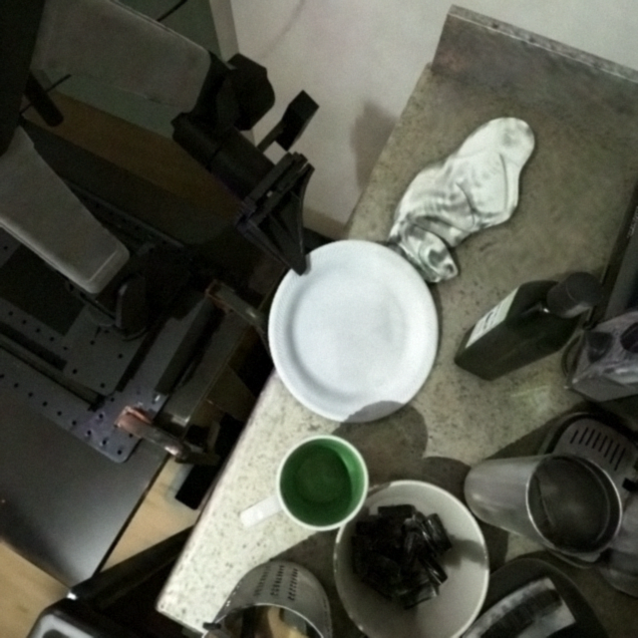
Judging by eye, the white mug at (331, 485) is 0.560 m from the camera.
Judging by eye, the white plate at (361, 331) is 0.596 m from the camera.
Judging by eye, the surface at (353, 303) is 0.594 m from the camera.
Judging by eye, the stainless steel tumbler at (563, 504) is 0.466 m from the camera.
Judging by eye, the metal utensil holder at (316, 601) is 0.440 m from the camera.
Judging by eye, the dark bottle at (500, 340) is 0.476 m from the camera.
Looking through the camera, the surface at (510, 377) is about 0.610 m away.
A string stretched from the dark bottle at (500, 340) to the metal utensil holder at (316, 601) would measure 0.305 m.
